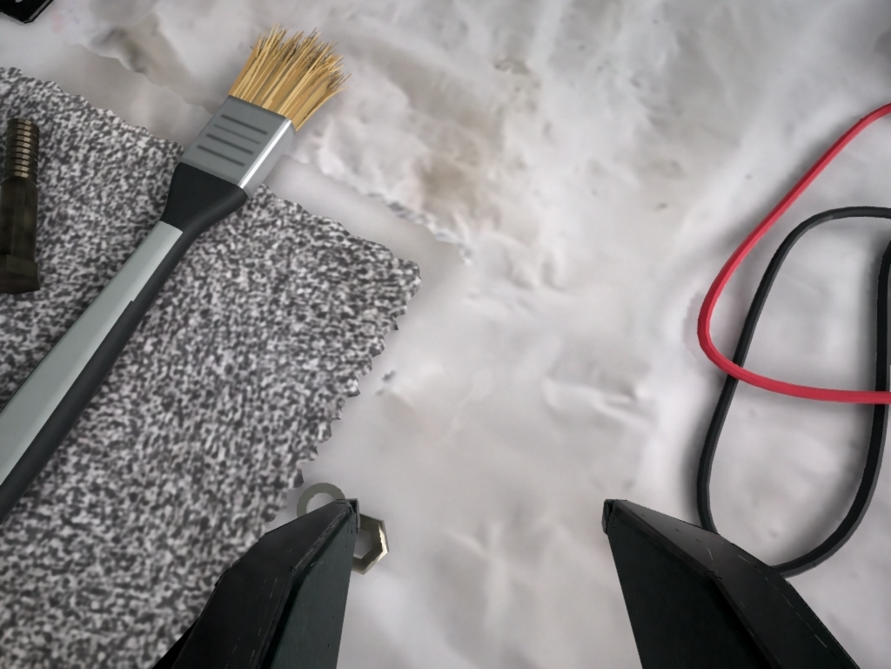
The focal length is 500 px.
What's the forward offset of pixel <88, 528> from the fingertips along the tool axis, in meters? 0.038
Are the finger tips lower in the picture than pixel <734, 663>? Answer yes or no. No.
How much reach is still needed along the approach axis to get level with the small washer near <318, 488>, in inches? 1.8
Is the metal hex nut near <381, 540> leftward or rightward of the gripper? left
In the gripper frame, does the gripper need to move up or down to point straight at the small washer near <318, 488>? down
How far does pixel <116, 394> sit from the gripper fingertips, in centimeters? 11.5
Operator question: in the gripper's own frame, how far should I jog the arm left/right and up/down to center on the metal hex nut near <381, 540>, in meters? 0.022 to the left / 0.036 down
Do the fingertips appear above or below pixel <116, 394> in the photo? Below.
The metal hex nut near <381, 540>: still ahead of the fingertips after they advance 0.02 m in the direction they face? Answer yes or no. Yes.
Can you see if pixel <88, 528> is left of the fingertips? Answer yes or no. Yes.
